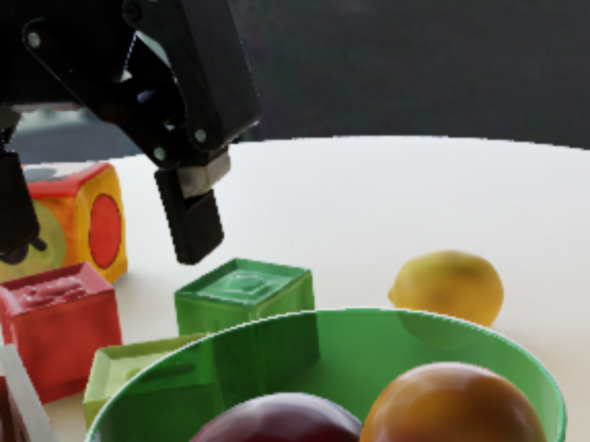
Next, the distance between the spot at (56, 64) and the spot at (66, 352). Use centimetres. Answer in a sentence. Going straight from the spot at (56, 64) to the spot at (66, 352) covers 24.2cm.
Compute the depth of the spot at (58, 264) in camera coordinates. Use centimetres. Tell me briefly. The scene depth at the spot at (58, 264) is 62.2cm.
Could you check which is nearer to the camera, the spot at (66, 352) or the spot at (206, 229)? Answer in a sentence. Of the spot at (66, 352) and the spot at (206, 229), the lower depth value goes to the spot at (206, 229).
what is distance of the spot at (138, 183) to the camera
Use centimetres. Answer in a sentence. The camera sees the spot at (138, 183) at a depth of 92.5cm.
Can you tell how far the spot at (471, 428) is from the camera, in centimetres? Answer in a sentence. Looking through the camera, the spot at (471, 428) is about 28.1cm away.
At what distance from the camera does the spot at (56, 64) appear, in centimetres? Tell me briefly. The spot at (56, 64) appears at a camera distance of 31.0cm.
